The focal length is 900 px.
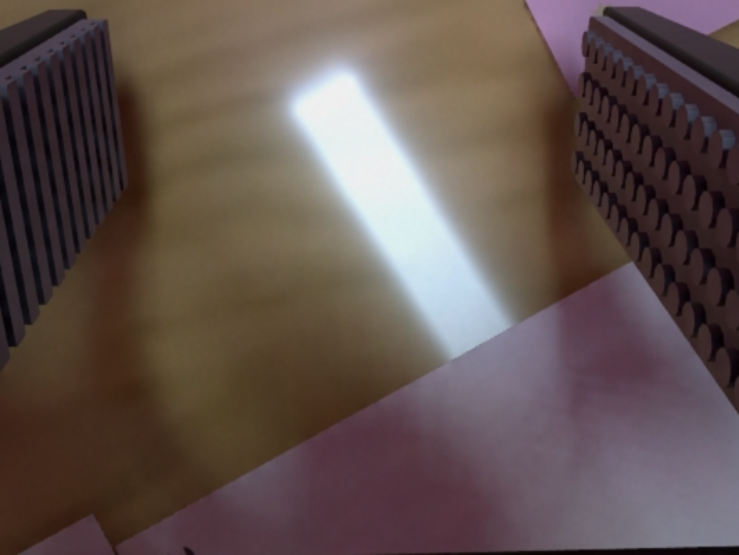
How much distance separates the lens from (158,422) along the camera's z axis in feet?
0.453

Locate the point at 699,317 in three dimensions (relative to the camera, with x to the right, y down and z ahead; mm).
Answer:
(28, 3, 77)

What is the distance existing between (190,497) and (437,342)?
4.5cm

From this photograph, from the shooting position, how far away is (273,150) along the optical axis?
5.46 inches

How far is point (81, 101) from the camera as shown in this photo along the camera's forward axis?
10.2 centimetres

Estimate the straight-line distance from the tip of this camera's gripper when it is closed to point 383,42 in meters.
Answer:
0.022

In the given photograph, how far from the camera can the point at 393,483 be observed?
138mm

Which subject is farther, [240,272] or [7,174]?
[240,272]

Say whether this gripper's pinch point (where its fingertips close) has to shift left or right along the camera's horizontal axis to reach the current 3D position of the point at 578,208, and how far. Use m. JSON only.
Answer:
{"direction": "right", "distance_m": 0.035}

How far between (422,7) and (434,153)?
2.3 centimetres

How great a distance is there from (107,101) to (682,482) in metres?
0.100

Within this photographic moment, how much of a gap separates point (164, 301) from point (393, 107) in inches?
1.81

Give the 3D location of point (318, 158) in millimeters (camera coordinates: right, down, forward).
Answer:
(-8, -18, 139)

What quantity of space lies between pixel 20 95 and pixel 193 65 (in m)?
0.057

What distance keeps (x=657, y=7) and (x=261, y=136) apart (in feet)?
0.210

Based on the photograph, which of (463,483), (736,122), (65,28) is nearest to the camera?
(736,122)

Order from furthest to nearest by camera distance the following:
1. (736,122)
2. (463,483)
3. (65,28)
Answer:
(463,483) > (65,28) > (736,122)

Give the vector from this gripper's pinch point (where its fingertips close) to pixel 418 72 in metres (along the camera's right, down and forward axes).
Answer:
(0.010, -0.007, 0.018)

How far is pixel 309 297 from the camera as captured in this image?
0.139 meters

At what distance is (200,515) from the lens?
137mm

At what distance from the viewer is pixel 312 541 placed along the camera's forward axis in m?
0.137

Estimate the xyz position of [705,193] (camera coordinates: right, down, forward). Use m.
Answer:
(0.028, -0.007, 0.074)

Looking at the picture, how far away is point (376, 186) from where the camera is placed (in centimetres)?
13.9

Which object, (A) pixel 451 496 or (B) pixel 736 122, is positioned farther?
(A) pixel 451 496

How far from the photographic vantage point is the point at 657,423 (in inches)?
5.41

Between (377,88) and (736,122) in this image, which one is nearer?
(736,122)

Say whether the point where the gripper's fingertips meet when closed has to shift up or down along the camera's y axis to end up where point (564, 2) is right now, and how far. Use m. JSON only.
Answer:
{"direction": "up", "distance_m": 0.018}
